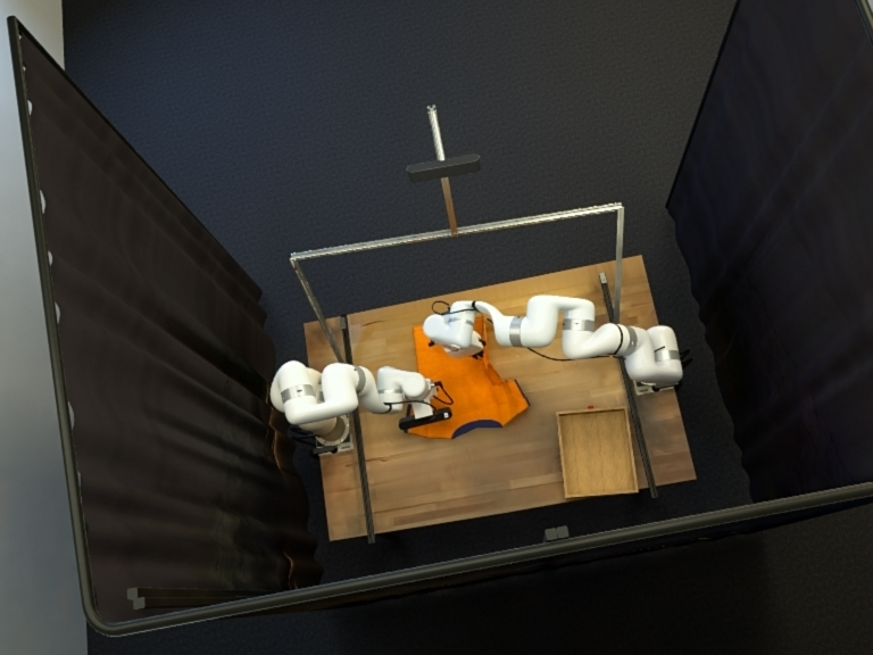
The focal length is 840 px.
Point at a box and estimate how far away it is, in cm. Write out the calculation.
Pixel: (599, 464)
Edges: (591, 406), (601, 495)
Size in pixels = √((601 - 591)² + (495 - 406)²) = 90 px
Actual size ≈ 29.0 cm
Distance = focal length × actual size / size in pixels = 840 × 29.0 / 90 = 270.7 cm
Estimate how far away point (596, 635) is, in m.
3.309
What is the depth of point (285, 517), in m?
3.247
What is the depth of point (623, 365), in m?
2.793
